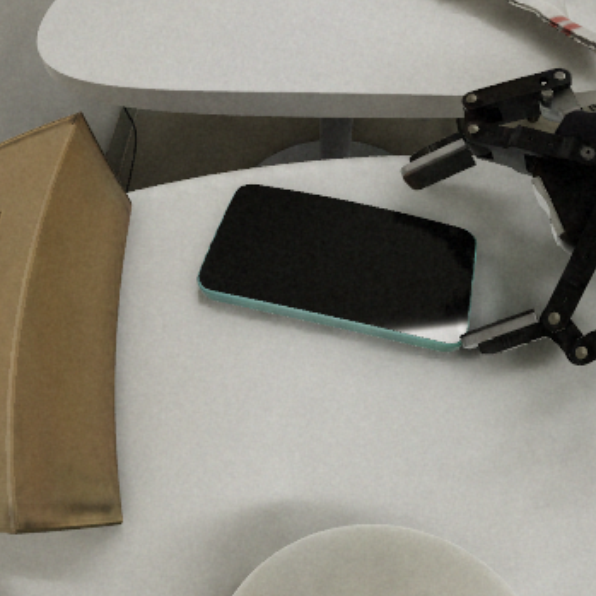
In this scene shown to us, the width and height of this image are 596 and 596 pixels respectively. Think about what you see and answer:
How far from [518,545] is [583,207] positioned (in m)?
0.16

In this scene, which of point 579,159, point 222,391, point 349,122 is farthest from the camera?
point 349,122

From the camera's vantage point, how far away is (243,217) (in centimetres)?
22.1

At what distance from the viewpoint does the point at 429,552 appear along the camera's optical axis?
98 mm

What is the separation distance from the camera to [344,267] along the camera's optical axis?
0.665 ft

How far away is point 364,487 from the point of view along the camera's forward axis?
16.8 cm

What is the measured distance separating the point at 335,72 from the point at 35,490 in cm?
31.7

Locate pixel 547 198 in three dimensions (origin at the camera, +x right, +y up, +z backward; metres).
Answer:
(0.109, 0.049, -0.160)

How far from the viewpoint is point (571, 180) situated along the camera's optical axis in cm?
15.4

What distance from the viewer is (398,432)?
0.580 ft

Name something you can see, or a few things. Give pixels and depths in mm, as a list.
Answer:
- phone (321, 260): 205 mm

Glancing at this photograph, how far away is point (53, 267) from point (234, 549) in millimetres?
143

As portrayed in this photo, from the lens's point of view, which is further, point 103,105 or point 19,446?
point 103,105

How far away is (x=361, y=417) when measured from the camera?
182mm

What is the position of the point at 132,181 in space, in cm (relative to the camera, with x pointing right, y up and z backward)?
(-55.3, 38.6, -127.3)

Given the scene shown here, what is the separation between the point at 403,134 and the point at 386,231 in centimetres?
122.1

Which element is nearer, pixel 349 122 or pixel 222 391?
pixel 222 391

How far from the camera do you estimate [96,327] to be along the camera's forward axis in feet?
0.61
